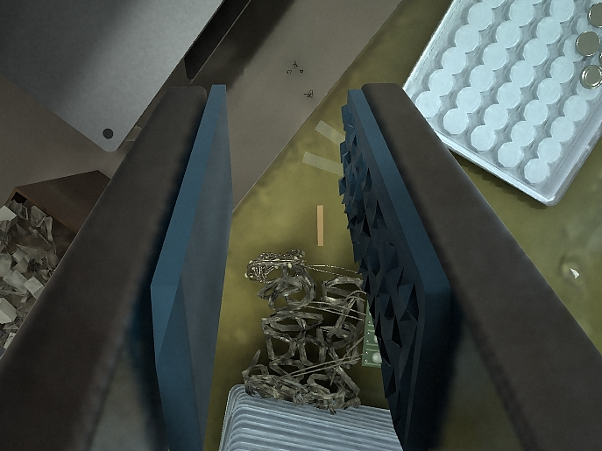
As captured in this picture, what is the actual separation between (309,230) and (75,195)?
0.578 meters

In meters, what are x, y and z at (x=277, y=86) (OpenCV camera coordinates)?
(-0.039, -0.230, 0.983)

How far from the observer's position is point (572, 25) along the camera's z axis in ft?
0.942

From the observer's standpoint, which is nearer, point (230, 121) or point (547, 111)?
point (547, 111)

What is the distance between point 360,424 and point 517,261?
26.9cm

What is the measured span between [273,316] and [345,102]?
113 millimetres

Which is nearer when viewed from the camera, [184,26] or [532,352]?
[532,352]

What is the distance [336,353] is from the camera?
0.318 metres

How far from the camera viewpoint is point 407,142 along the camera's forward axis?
68 mm

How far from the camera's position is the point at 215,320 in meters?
0.067

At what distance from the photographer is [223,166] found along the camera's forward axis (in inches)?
3.19

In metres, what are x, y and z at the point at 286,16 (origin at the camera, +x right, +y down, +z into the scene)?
(-0.023, -0.339, 0.967)

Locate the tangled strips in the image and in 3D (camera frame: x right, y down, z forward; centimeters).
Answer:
(268, 389), at (-1.5, 7.8, 28.2)

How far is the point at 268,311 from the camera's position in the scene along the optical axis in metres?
0.313

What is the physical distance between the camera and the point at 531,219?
0.311 meters

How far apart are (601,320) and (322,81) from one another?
2.413 ft

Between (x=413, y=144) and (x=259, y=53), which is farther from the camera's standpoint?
(x=259, y=53)

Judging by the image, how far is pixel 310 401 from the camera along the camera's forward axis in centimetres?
30.1
